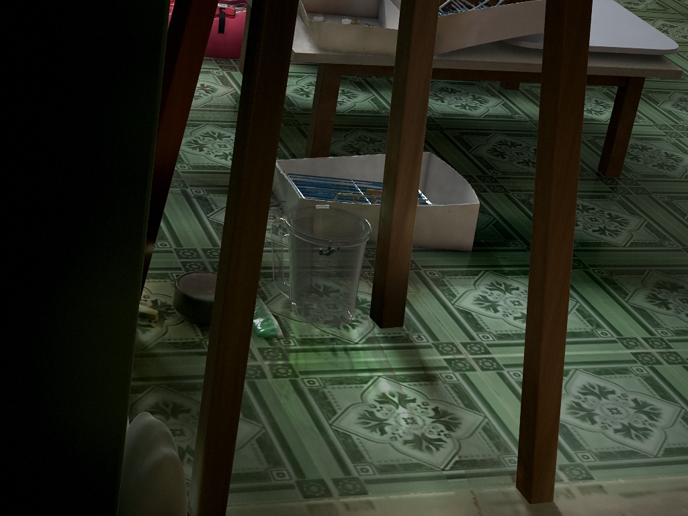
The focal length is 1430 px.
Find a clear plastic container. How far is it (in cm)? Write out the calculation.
Location: (328, 230)
Opposite edges: (301, 321), (327, 203)
Apparent size = √((327 − 301)² + (321 − 203)²) = 121 px
Real size ≈ 18.5 cm
Depth = focal length × real size / apparent size = 1430 × 18.5 / 121 = 218.6 cm
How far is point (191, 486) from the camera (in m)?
1.656
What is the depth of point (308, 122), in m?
2.940
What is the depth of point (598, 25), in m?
2.921
